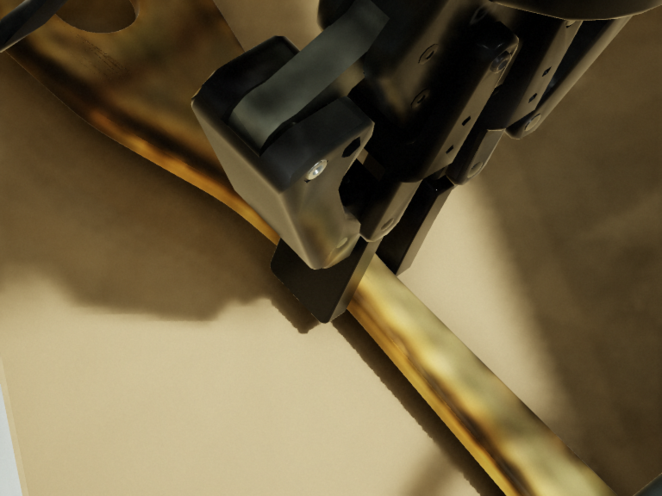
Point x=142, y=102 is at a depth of 430 millimeters.
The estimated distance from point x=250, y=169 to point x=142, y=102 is 112 millimeters.
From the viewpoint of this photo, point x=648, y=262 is 478 millimeters away.
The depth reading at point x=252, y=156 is 321 millimeters.
